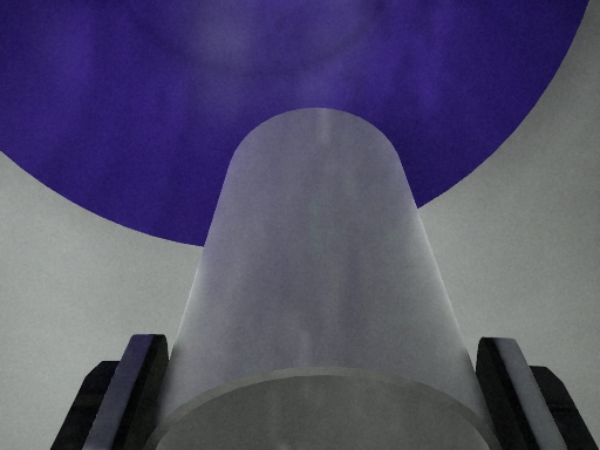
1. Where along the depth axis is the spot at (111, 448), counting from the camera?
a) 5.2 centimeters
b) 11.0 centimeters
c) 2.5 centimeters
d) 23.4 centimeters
b)
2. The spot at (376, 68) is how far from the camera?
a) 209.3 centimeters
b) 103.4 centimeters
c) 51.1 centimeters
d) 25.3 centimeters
d)
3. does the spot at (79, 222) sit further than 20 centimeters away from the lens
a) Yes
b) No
a)
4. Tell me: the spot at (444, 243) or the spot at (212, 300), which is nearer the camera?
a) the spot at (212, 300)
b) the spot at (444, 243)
a)
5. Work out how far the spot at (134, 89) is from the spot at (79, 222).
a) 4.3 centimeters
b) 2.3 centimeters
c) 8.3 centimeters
c)
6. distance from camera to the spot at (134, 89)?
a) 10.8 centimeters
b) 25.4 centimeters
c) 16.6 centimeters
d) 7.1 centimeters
b)
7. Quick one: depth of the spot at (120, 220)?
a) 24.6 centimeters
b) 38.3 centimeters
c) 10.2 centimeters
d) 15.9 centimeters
a)
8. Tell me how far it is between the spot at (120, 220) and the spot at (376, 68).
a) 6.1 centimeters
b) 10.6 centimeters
b)
